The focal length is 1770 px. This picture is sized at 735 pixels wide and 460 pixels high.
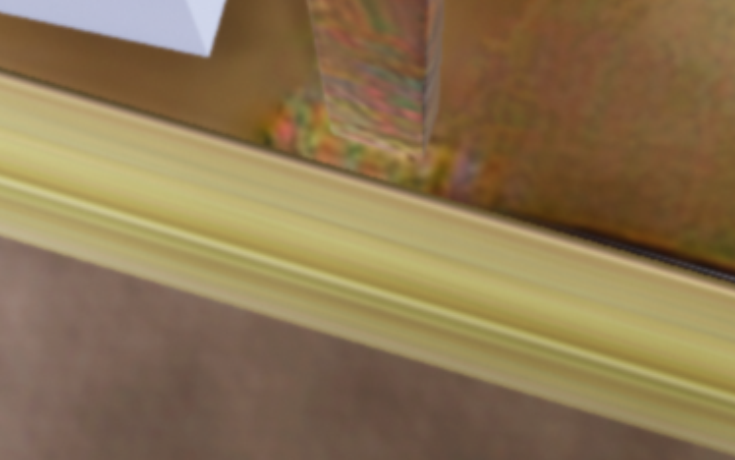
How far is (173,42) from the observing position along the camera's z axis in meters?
0.378

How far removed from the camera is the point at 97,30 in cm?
38.3

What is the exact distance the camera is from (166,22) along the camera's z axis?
36.5cm

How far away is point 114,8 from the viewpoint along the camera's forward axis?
1.193 feet

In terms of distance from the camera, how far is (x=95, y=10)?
1.209ft
